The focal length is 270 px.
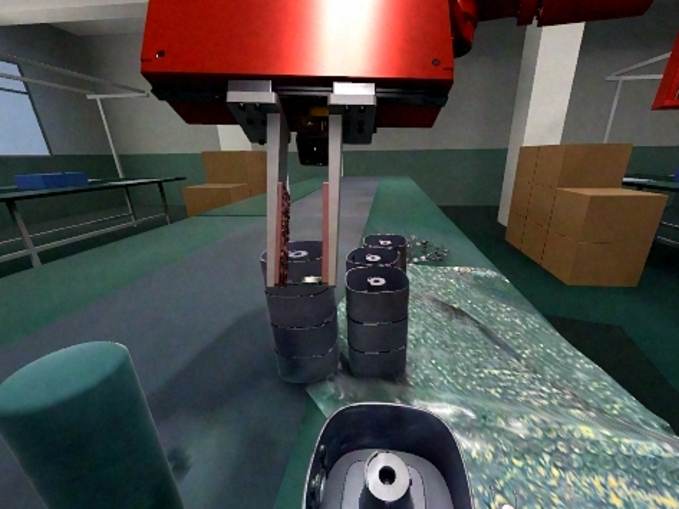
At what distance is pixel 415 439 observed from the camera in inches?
7.18

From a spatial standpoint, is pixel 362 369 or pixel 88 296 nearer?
pixel 362 369

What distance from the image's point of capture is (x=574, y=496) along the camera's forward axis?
0.710 feet

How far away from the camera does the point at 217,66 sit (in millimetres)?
147

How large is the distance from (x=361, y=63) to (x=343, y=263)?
2.131 feet

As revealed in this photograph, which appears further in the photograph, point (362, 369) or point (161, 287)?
point (161, 287)

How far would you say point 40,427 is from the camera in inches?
5.61

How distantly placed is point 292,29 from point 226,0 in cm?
3.9

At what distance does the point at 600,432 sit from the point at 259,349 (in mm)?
430

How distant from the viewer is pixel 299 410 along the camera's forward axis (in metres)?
0.338

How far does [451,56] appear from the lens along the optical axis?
143mm

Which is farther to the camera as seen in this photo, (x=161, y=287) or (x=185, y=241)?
(x=185, y=241)

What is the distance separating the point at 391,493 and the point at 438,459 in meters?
0.056

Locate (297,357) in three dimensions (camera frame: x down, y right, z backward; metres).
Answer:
(0.130, -0.046, -0.352)

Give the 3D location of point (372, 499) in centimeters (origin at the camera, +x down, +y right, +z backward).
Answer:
(12.3, 1.9, -13.8)

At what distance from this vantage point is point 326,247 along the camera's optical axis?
5.52 inches

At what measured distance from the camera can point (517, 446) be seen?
10.00 inches
